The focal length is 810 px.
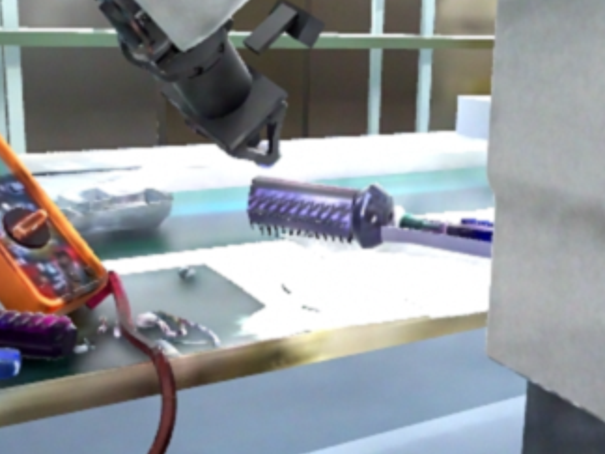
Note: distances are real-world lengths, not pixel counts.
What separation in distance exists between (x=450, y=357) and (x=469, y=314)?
5.856 feet

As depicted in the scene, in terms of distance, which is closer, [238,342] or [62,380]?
[62,380]

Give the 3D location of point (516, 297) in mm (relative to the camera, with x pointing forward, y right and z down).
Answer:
(526, 139, 46)

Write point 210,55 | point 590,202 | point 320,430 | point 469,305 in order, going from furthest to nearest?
1. point 320,430
2. point 469,305
3. point 210,55
4. point 590,202

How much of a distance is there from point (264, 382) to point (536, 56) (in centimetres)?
189.6

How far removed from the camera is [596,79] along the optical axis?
43.6cm

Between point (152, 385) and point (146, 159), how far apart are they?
878 mm

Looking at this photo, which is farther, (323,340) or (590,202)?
(323,340)

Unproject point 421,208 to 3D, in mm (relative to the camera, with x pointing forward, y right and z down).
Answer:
(1243, 183, -29)

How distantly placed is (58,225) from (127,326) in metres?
0.13

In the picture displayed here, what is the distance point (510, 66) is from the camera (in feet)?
1.62

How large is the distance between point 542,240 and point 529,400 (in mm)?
125

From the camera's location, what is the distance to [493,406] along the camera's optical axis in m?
2.15

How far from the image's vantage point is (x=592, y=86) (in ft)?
1.44

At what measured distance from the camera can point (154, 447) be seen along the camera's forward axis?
56.0cm

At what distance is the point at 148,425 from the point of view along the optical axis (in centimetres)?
203.0

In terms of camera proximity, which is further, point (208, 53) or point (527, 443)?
point (208, 53)

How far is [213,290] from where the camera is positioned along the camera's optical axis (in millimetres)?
748

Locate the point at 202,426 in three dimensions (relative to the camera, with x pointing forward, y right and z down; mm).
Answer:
(2024, -247, 494)

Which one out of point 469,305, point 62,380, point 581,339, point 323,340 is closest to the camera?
point 581,339

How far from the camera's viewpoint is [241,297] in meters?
0.73

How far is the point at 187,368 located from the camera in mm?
605

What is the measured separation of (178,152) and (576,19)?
1.14 metres
